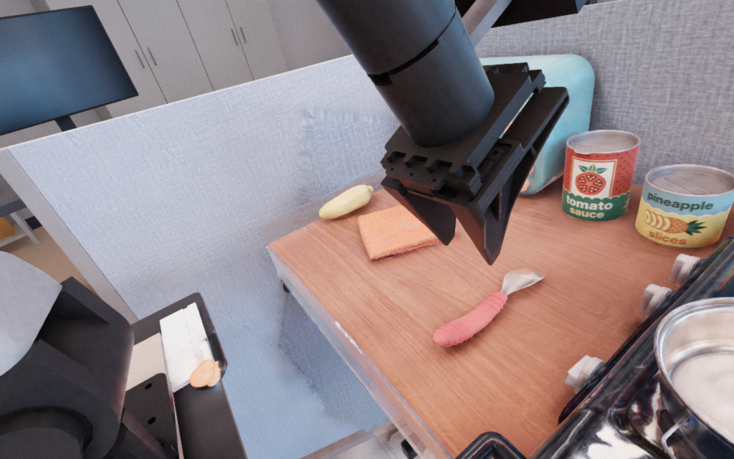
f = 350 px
Is the spoon at (474, 323) or the tomato sauce can at (594, 181) the nearer one?
spoon
I want to know how far the yellow banana at (346, 199) is from the camera. Give it in centimeters. Just the number.
51
How far away does the spot at (722, 399) sit from the point where this was shot? Give it in centimeters. Just the number.
17
From where this photo was taken, how far away is the spot at (444, 178)? Give it in centimeters. Just the number.
20
How far is the yellow banana at (346, 199) from the tomato sauce can at (594, 181)? Give it in centimeters. Just the number.
30
What's the camera's distance to the spot at (409, 101)? Give it in centimeters. Just the number.
19
Estimate how far the spot at (722, 399) lies from the spoon at (474, 323) in the physical scene. Give it in centimeters. Just the number.
15
